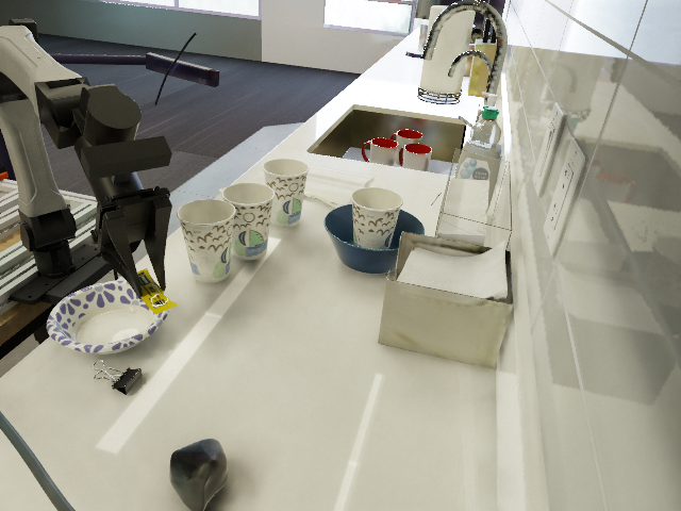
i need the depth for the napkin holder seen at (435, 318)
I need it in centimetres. ~66.5 centimetres
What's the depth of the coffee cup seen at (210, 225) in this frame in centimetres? ~74.2 centimetres
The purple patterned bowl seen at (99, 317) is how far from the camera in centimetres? ~71.8 centimetres
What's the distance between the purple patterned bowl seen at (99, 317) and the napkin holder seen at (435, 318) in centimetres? ~47.1 centimetres
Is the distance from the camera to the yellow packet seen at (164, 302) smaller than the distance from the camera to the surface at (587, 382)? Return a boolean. false
